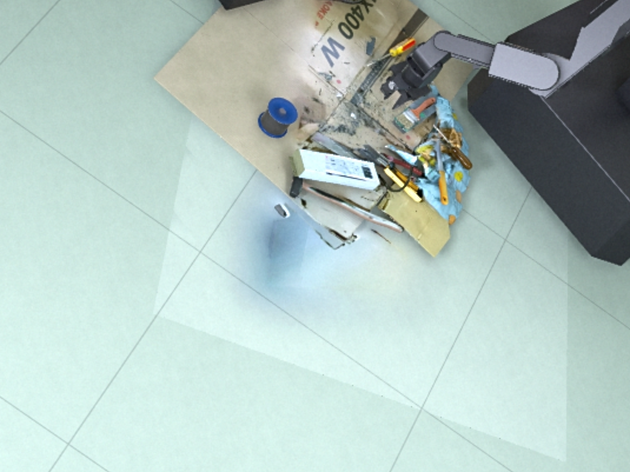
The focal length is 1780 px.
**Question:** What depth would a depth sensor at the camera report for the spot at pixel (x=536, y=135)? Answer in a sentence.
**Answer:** The spot at pixel (x=536, y=135) lies at roughly 14.4 feet from the camera.

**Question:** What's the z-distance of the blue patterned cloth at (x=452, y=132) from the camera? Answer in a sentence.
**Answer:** The camera sees the blue patterned cloth at (x=452, y=132) at a depth of 14.5 feet.

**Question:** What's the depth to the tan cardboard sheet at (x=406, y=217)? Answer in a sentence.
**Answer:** In this image, the depth of the tan cardboard sheet at (x=406, y=217) is roughly 13.8 feet.

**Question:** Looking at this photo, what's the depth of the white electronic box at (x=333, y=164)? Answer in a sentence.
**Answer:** Relative to the camera, the white electronic box at (x=333, y=164) sits at a depth of 13.6 feet.

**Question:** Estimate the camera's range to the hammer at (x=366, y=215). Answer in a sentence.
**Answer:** By my estimate, the hammer at (x=366, y=215) is 13.6 feet from the camera.

